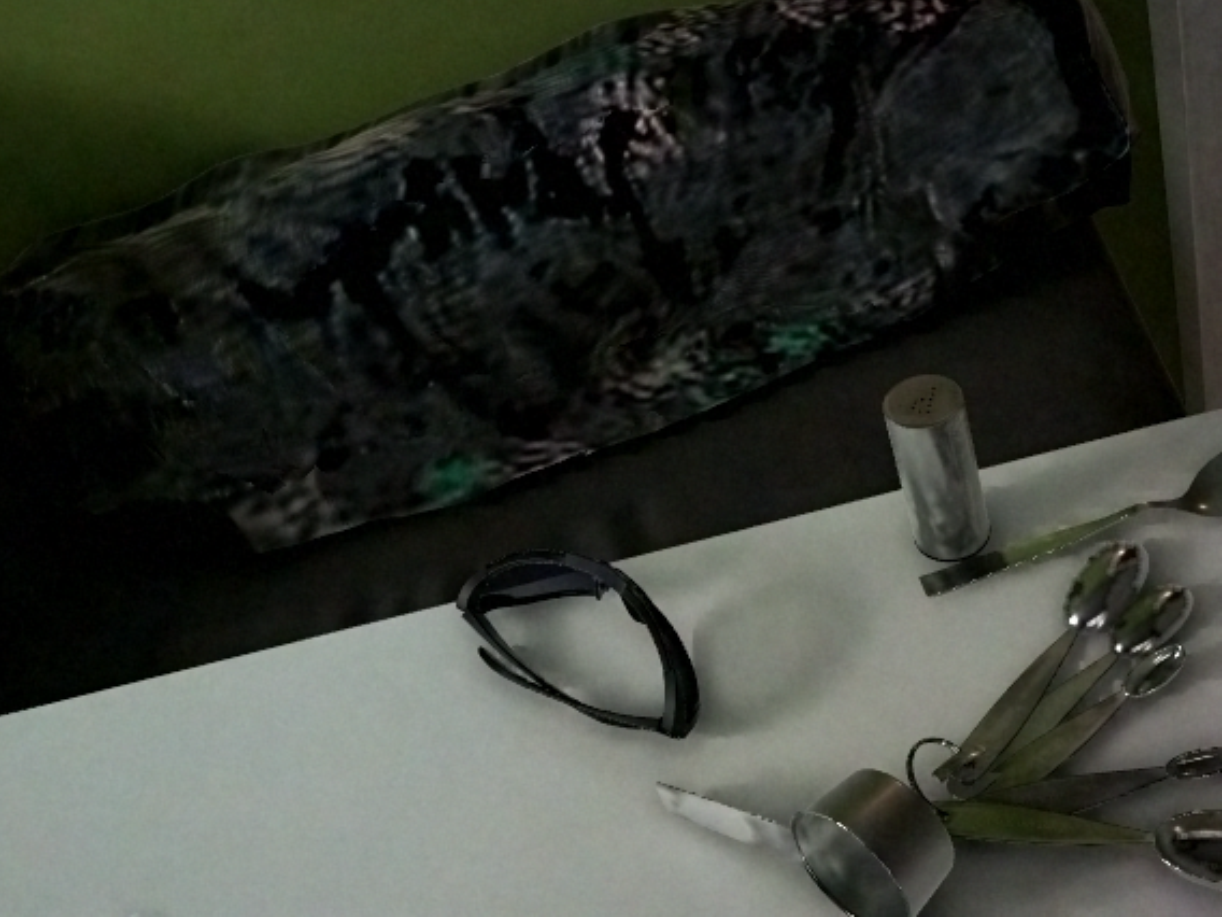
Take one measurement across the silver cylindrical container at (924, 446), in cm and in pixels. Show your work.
True size: about 3.1 cm
Opposite edges: (899, 476), (974, 458)
Apparent size = sqrt((974 - 899)^2 + (476 - 458)^2) = 77 px
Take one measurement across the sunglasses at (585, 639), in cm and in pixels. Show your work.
True size: about 6.2 cm
Opposite edges: (558, 701), (618, 568)
Apparent size = sqrt((618 - 558)^2 + (701 - 568)^2) = 146 px
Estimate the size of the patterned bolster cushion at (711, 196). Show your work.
True size: about 82.0 cm
Opposite edges: (0, 457), (1114, 49)
Apparent size = sqrt((1114 - 0)^2 + (457 - 49)^2) = 1186 px
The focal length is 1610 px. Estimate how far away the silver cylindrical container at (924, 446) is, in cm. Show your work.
Distance from the camera = focal length * true size / apparent size = 1610 * 3.1 / 77 = 64.8 cm
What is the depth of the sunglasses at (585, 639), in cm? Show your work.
Distance from the camera = focal length * true size / apparent size = 1610 * 6.2 / 146 = 68.4 cm
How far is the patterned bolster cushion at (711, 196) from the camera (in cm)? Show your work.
Distance from the camera = focal length * true size / apparent size = 1610 * 82.0 / 1186 = 111.3 cm
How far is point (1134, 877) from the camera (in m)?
0.56
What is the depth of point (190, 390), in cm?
113.7
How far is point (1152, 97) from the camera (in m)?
1.24
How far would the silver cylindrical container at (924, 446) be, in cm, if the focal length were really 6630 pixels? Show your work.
Distance from the camera = focal length * true size / apparent size = 6630 * 3.1 / 77 = 266.9 cm
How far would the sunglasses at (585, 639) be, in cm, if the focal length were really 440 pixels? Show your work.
Distance from the camera = focal length * true size / apparent size = 440 * 6.2 / 146 = 18.7 cm
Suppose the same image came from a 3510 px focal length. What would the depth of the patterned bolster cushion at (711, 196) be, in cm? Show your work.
Distance from the camera = focal length * true size / apparent size = 3510 * 82.0 / 1186 = 242.7 cm
